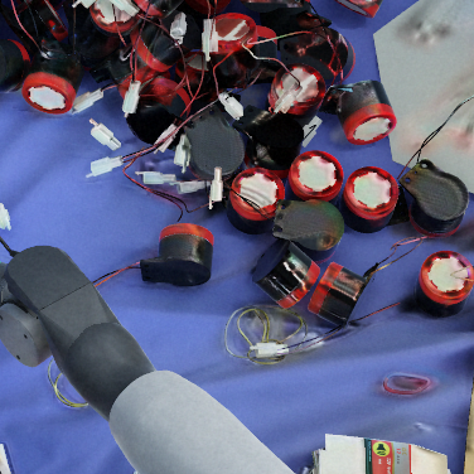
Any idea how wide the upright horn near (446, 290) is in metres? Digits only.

0.05

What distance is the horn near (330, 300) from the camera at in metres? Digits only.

3.06

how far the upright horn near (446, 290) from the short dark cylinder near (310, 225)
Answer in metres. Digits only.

0.15

